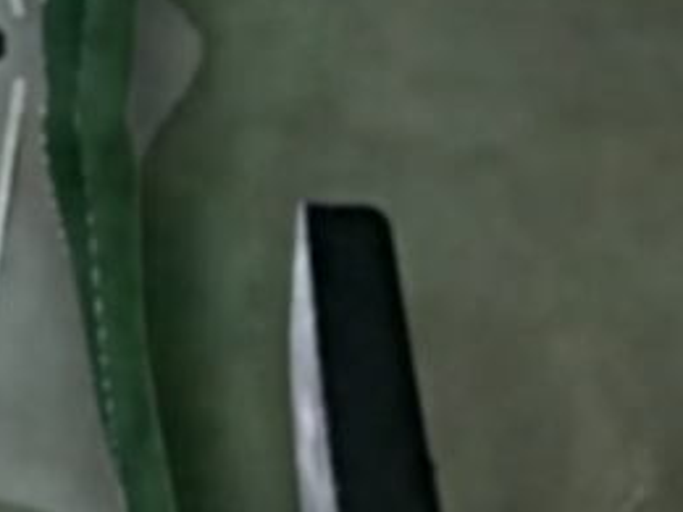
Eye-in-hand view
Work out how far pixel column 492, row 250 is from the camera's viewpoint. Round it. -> 18 centimetres
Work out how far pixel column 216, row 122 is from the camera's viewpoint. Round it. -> 20 centimetres
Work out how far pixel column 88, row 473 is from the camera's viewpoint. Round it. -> 21 centimetres
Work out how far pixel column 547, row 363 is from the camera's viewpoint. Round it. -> 18 centimetres
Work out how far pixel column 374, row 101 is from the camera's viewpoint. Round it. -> 18 centimetres
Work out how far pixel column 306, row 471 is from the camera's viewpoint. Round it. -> 12 centimetres
